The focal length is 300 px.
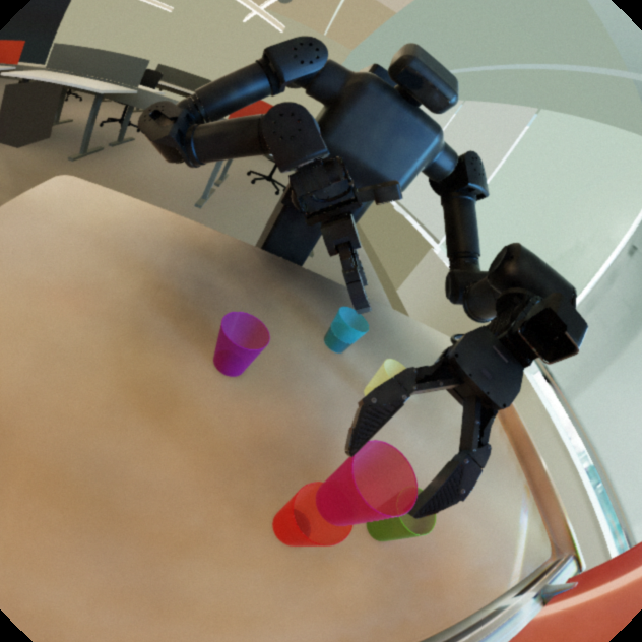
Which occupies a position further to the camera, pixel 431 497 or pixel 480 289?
pixel 480 289

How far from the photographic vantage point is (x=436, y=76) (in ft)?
1.289

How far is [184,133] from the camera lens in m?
0.395

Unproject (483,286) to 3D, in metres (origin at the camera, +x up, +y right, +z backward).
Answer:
(0.057, 0.271, -0.445)

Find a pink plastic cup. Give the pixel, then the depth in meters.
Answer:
[354, 483], 0.214 meters

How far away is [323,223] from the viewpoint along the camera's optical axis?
49.1 cm

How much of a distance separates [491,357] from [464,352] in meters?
0.030

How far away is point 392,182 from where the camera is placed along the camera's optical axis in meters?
0.457

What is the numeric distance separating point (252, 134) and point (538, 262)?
1.505ft

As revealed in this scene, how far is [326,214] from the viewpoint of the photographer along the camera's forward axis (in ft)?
1.570

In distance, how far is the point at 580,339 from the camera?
0.564ft

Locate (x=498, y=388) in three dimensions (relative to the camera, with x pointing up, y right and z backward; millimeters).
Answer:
(-63, 164, -237)

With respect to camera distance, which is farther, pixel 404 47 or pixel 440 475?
pixel 404 47

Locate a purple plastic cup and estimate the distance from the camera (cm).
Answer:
(248, 344), 47.6 cm

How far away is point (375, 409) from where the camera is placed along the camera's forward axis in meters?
0.242

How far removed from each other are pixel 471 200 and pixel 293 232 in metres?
0.519

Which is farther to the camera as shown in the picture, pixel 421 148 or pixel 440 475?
pixel 421 148

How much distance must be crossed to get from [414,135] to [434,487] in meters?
0.624

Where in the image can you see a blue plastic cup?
(351,329)

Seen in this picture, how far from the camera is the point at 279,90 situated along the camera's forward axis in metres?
0.473
